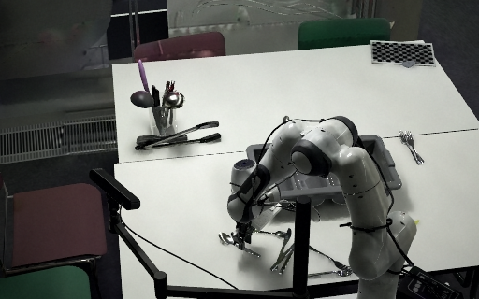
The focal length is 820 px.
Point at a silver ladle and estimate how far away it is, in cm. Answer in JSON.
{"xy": [174, 97], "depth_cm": 310.4}
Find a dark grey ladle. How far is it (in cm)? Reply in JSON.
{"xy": [138, 101], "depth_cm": 311.4}
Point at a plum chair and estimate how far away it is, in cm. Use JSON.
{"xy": [76, 222], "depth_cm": 335.3}
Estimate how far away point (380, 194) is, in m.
2.212
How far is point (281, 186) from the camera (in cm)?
307.7
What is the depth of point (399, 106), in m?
3.533
